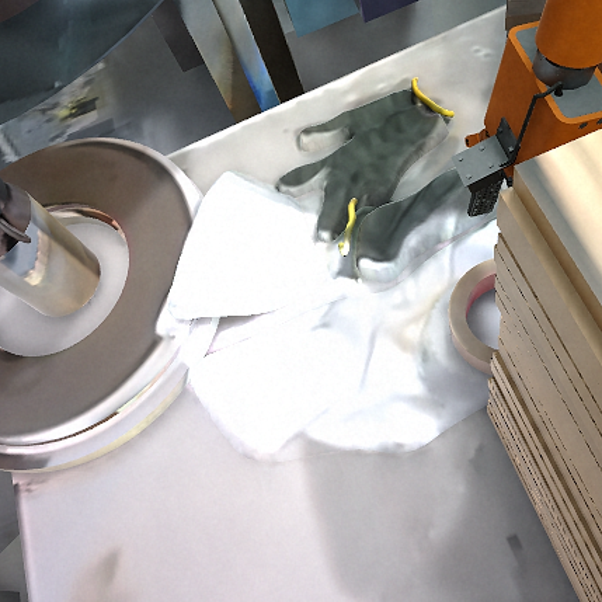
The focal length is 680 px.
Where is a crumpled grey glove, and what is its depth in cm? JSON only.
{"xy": [437, 215], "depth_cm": 69.7}
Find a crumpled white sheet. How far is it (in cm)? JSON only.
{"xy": [305, 380], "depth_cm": 68.3}
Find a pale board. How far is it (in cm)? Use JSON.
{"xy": [515, 319], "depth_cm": 38.3}
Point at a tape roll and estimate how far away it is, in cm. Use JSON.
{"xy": [476, 279], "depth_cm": 64.2}
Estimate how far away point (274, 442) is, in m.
0.66
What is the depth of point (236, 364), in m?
0.71
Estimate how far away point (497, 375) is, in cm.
51.1
